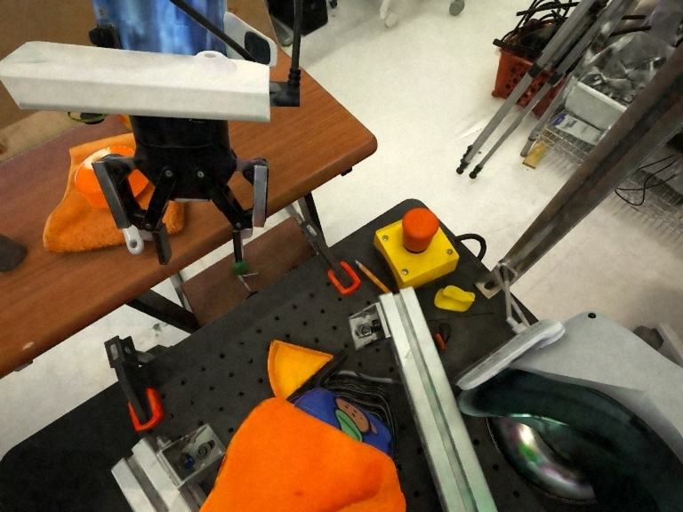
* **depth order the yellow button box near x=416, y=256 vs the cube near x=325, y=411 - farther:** the yellow button box
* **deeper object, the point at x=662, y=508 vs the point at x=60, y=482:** the point at x=60, y=482
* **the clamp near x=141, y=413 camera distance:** 34.8 centimetres
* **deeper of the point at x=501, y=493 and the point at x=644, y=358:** the point at x=501, y=493
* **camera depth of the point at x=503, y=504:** 30.1 centimetres
